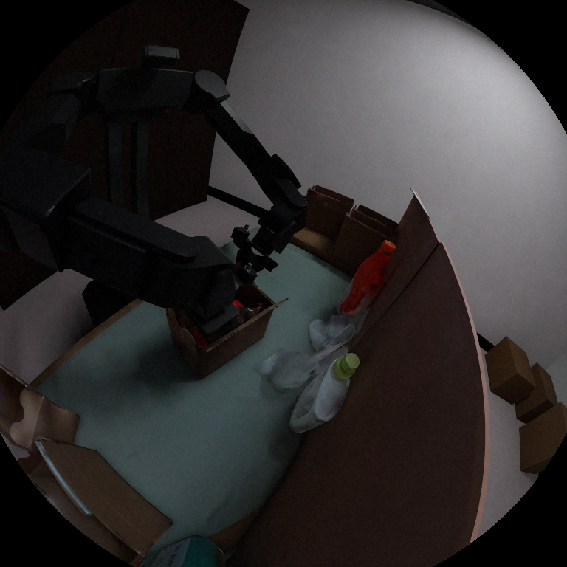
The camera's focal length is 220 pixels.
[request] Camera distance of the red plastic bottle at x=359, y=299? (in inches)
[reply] 25.5
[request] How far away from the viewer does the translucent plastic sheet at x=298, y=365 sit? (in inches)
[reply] 19.2
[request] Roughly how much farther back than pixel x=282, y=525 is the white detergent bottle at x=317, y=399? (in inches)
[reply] 6.8
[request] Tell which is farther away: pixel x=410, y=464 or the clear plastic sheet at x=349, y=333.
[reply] clear plastic sheet at x=349, y=333
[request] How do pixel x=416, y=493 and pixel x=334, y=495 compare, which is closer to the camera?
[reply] pixel x=416, y=493
